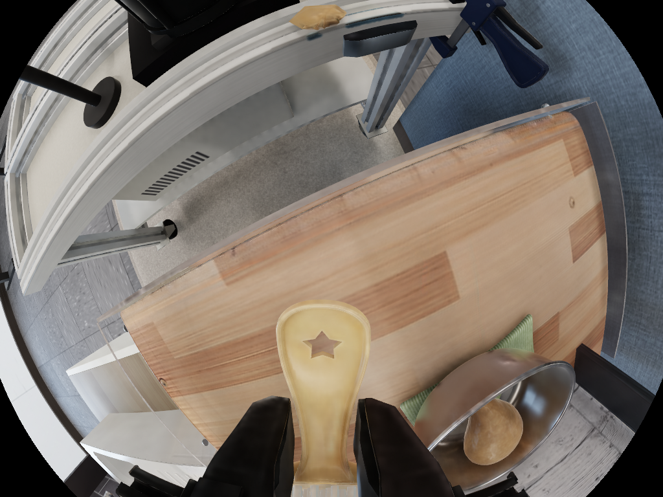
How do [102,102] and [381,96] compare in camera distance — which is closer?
[102,102]

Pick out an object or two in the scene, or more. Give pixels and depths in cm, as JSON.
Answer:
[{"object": "chicken drumstick", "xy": [494, 445], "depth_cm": 9.3}, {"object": "yellow brush", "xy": [316, 393], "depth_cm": 6.9}]

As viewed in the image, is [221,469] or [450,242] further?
[450,242]

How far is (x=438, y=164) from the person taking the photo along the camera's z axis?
114 mm

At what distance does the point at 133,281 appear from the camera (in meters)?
0.662

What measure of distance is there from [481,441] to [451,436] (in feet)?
0.135

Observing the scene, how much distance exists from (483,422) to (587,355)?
5.34 inches

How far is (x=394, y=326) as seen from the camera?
4.97 inches

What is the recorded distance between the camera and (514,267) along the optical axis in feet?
0.398

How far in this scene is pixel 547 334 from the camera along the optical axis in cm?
12.8

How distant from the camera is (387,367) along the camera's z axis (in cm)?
13.0

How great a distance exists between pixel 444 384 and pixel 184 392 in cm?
17.5

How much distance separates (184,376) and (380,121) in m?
0.551

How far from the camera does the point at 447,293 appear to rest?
0.405 ft

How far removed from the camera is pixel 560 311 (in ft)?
0.413

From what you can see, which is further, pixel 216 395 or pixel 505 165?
pixel 216 395

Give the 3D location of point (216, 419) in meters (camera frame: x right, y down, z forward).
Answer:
(-0.086, 0.128, 0.139)

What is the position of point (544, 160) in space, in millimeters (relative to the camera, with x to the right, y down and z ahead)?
(142, -59, 112)
